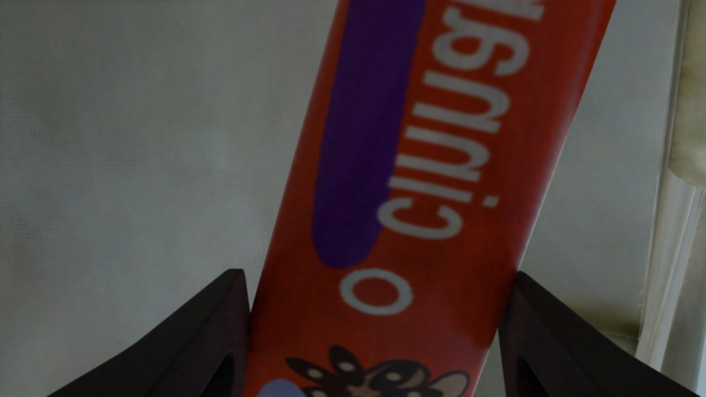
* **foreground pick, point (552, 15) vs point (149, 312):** point (552, 15)
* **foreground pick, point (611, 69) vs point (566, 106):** point (566, 106)
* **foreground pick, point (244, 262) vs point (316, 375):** point (316, 375)
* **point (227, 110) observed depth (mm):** 183
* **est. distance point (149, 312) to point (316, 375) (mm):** 73
